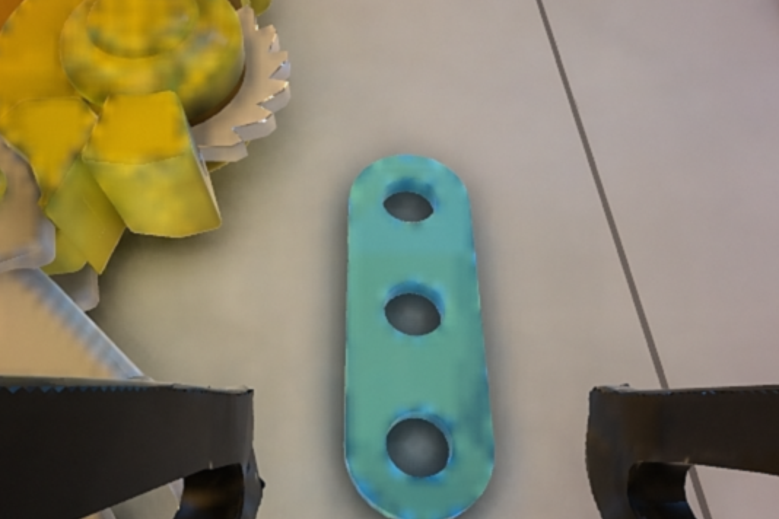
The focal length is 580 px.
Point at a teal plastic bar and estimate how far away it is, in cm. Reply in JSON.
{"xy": [375, 353], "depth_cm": 14.3}
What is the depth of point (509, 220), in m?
0.17
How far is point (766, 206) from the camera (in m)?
0.17
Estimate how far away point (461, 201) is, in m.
0.17
